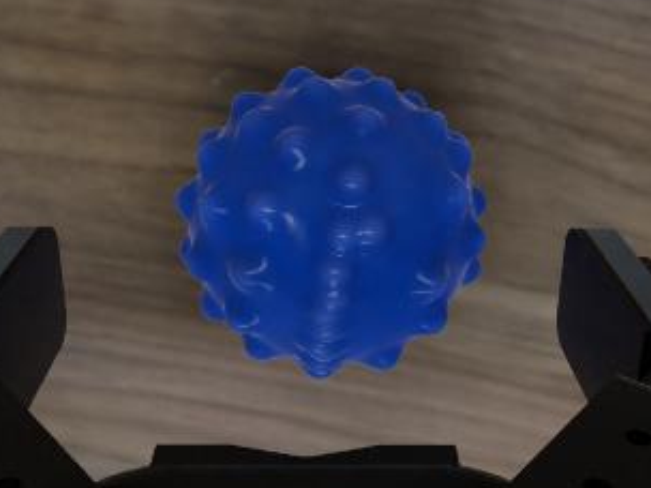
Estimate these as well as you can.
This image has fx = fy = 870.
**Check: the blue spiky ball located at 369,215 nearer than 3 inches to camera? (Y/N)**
N.

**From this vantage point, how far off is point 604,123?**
Around 7.8 inches.

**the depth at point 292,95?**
Around 6.3 inches.

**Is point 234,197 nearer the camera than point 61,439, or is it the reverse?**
Point 234,197.

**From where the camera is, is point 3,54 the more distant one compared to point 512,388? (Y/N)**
N.

